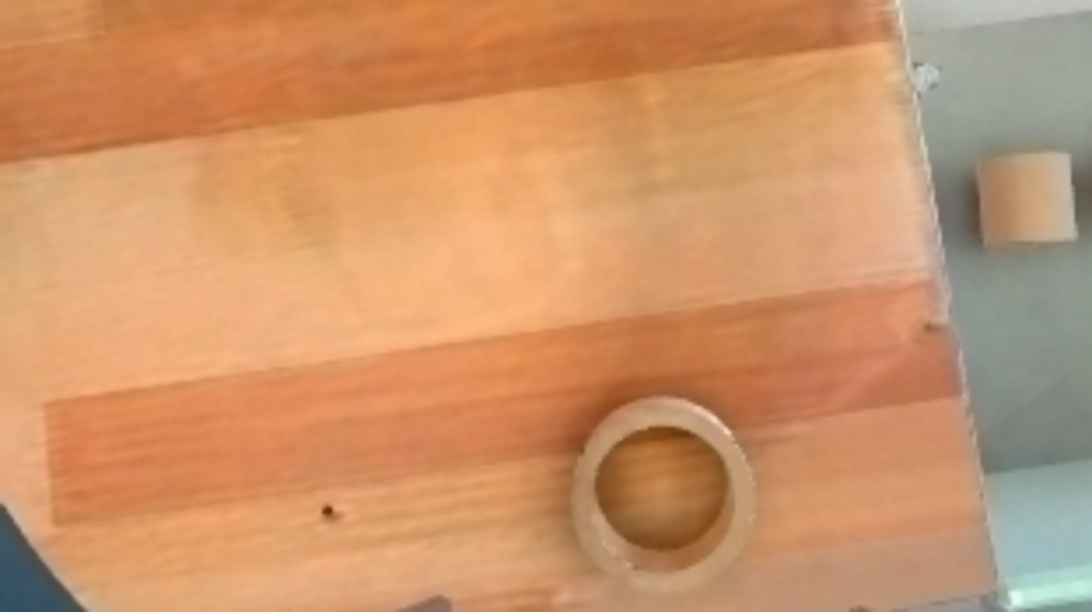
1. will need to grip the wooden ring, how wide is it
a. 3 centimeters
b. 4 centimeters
b. 4 centimeters
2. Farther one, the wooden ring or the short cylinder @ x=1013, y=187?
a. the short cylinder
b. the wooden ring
a. the short cylinder
